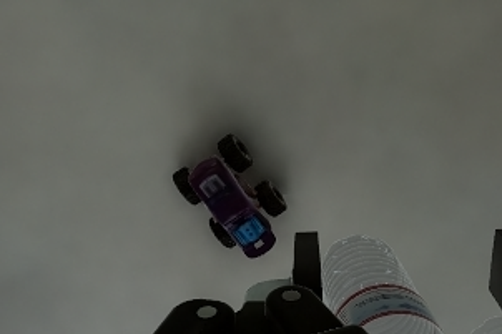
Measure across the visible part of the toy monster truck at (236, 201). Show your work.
Actual size ≈ 7.4 cm
Edge pixels: (205, 159), (271, 247)
Size in the image = √((271 − 205)² + (247 − 159)²) = 110 px
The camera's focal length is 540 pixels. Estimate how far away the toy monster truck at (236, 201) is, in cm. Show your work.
Distance from the camera = focal length × actual size ÷ size in the image = 540 × 7.4 ÷ 110 = 36.3 cm
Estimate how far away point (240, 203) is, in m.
0.356
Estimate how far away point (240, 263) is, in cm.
41.9
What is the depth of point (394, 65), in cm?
38.2
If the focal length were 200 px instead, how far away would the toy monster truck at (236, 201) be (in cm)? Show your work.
Distance from the camera = focal length × actual size ÷ size in the image = 200 × 7.4 ÷ 110 = 13.5 cm
